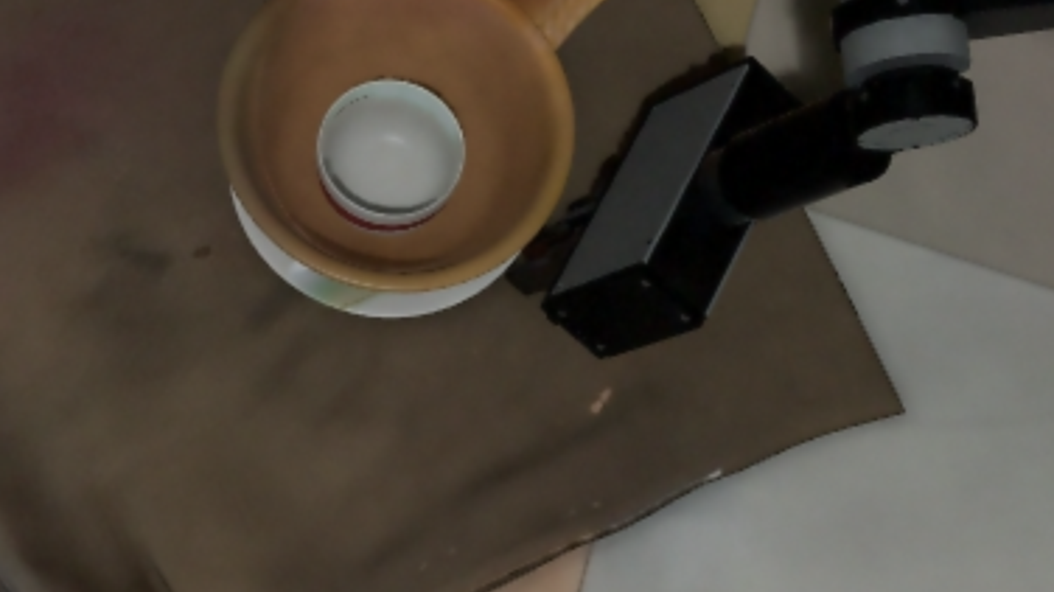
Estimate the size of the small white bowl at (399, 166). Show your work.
Real size ≈ 8.3 cm
Edges: (391, 79), (391, 235)
Size in pixels = 235 − 79 = 156 px
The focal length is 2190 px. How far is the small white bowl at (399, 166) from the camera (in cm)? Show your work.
Depth = focal length × real size ÷ size in pixels = 2190 × 8.3 ÷ 156 = 116.5 cm
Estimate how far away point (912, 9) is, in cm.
93.3
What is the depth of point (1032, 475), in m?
1.230
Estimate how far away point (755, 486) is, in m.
1.205
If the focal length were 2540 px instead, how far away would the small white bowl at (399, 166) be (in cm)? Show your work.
Depth = focal length × real size ÷ size in pixels = 2540 × 8.3 ÷ 156 = 135.1 cm
